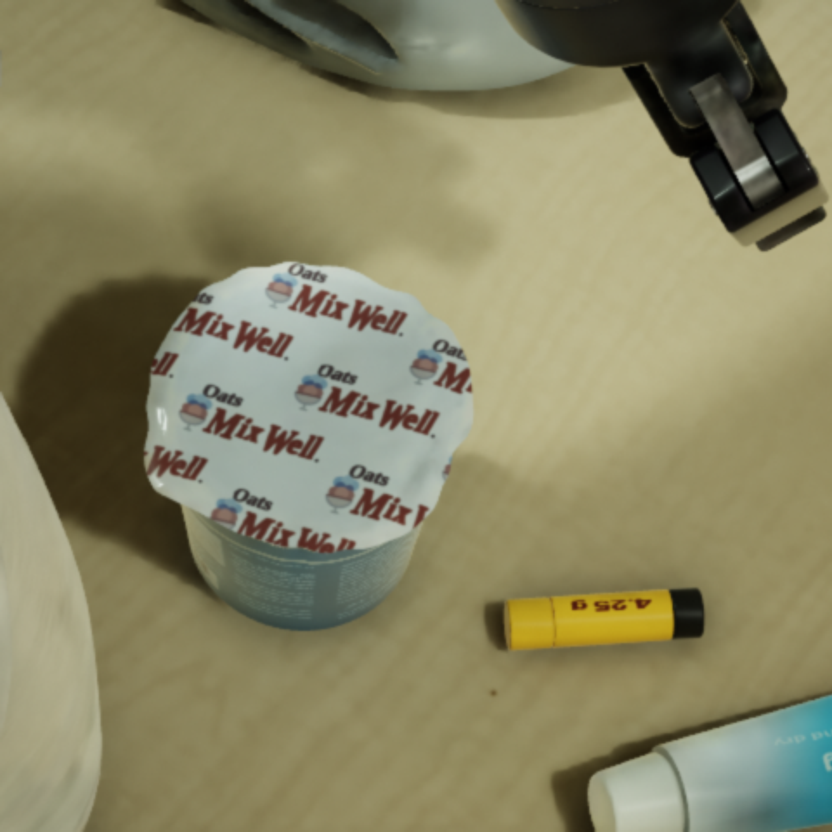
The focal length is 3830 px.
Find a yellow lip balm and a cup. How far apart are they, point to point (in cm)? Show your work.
Yellow lip balm: pixel (597, 611), depth: about 119.0 cm
Cup: pixel (252, 375), depth: about 114.3 cm
Gap across the image: about 12.7 cm
Depth gap = 119.0 - 114.3 = 4.7 cm
Total distance = sqrt(gap across the image^2 + depth gap^2) = sqrt(12.7^2 + 4.7^2) = 13.5 cm
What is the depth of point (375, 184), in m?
1.273
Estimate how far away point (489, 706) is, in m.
1.189
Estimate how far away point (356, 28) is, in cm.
126.9
